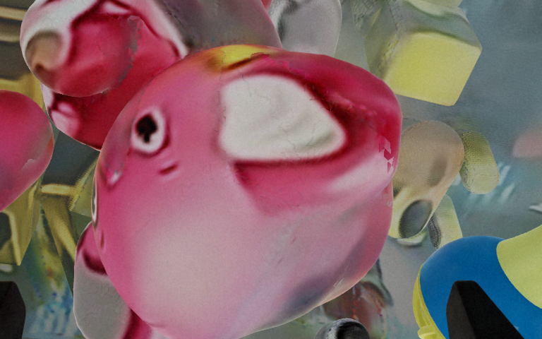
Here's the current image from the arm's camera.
Relative to the gripper, point (82, 113) is on the left.
Point (225, 80) is at a depth of 5.1 inches.
The gap from the gripper tips to point (228, 97) is around 1.6 inches.
